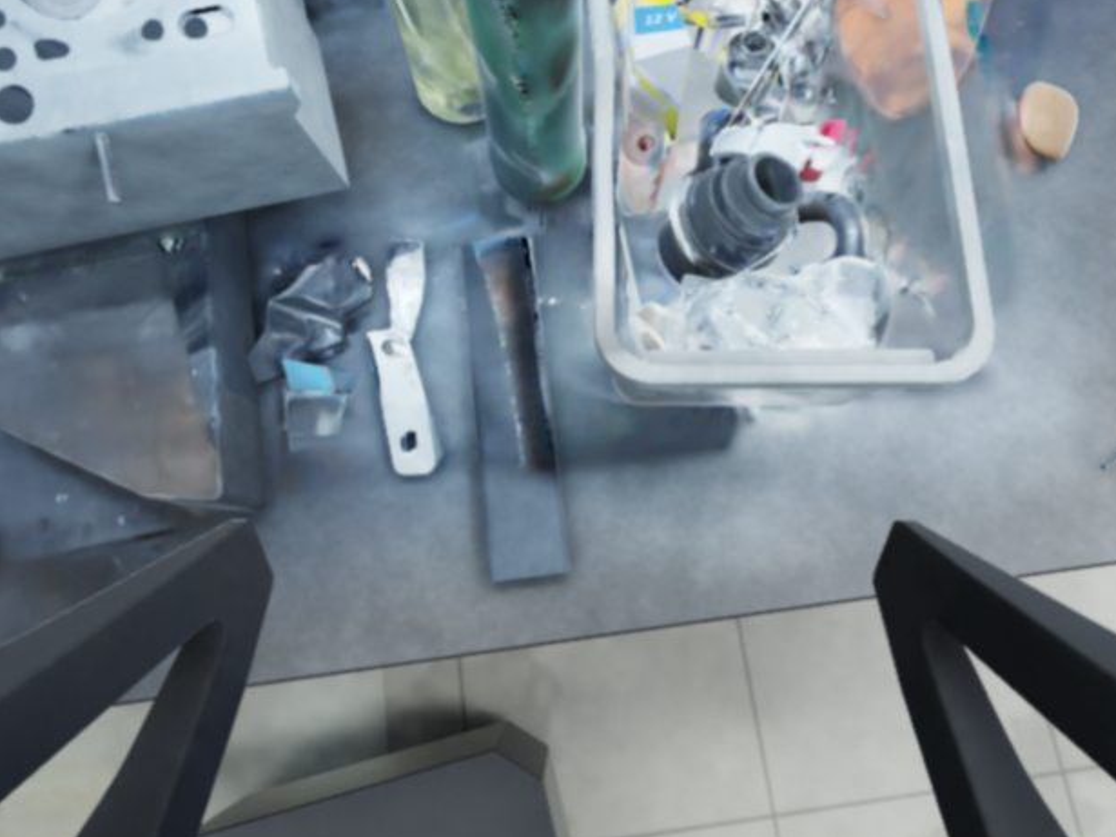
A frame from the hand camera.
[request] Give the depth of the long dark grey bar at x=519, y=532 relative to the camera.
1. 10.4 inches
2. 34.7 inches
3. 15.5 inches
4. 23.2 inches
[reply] 3.
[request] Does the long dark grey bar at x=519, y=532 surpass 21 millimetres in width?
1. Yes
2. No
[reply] 1.
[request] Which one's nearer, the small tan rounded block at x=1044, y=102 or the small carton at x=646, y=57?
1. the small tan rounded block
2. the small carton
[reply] 2.
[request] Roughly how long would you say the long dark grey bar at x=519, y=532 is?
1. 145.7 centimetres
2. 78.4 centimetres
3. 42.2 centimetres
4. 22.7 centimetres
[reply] 4.
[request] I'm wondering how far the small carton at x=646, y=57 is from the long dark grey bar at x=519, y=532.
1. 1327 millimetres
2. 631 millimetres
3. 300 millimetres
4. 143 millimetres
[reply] 3.
